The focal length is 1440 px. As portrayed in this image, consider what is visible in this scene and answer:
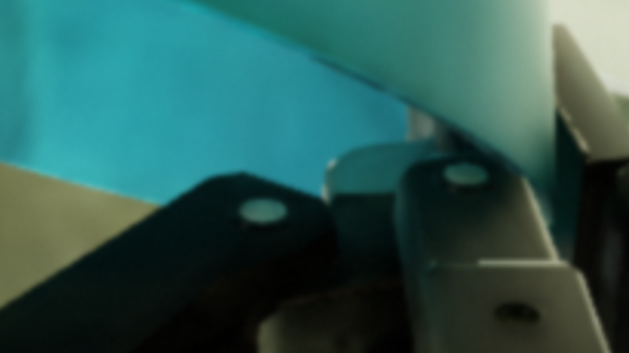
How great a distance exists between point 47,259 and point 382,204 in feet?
1.294

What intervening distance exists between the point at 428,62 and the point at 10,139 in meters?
0.111

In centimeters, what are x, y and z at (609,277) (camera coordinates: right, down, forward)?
(2.8, 0.9, 13.7)

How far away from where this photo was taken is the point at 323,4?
109mm

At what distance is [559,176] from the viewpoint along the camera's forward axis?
14.8 cm

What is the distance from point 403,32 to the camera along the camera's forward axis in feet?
0.374

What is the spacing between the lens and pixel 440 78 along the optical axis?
11.7 cm

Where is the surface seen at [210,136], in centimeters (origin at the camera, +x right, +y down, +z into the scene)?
(-1.5, -0.6, 21.0)

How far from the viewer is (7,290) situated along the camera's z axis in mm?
512

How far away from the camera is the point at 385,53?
0.367 feet

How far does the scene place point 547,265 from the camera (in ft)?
0.352

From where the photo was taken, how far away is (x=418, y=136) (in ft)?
0.540

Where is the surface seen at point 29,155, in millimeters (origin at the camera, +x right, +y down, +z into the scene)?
(-42, -3, 213)

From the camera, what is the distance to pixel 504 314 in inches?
3.96
